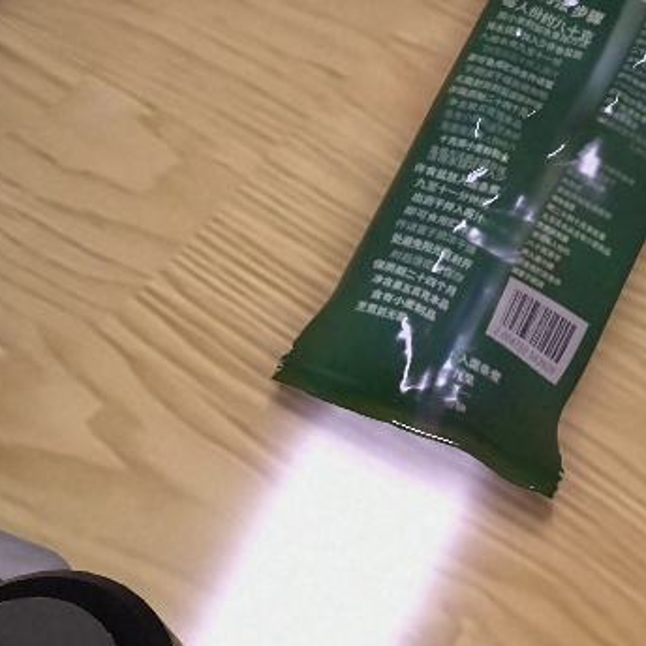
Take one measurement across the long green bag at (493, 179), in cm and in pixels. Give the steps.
Actual size ~ 8.3 cm
Endpoints: (411, 144), (643, 245)
Apparent size = sqrt((643 - 411)**2 + (245 - 144)**2) = 253 px
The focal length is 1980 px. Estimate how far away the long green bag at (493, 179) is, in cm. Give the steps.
Depth = focal length * actual size / apparent size = 1980 * 8.3 / 253 = 65.0 cm
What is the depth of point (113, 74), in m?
0.667
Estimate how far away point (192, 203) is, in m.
0.652
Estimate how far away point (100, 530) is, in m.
0.610
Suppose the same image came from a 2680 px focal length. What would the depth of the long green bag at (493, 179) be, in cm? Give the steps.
Depth = focal length * actual size / apparent size = 2680 * 8.3 / 253 = 87.9 cm
